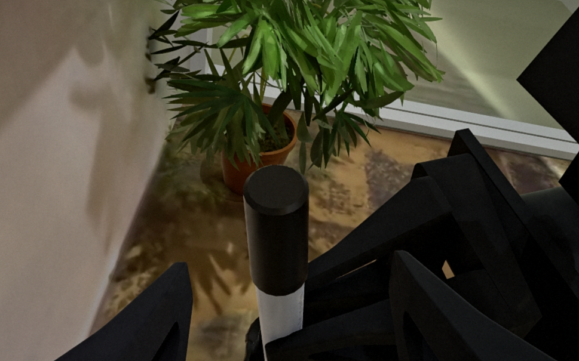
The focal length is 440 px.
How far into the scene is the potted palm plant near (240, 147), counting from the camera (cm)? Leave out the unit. 77.2
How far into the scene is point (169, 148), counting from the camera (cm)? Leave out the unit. 127.1
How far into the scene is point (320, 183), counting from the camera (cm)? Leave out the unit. 128.1
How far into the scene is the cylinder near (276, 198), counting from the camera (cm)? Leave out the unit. 10.2
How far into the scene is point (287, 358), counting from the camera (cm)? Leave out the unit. 16.0
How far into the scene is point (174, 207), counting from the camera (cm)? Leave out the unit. 112.5
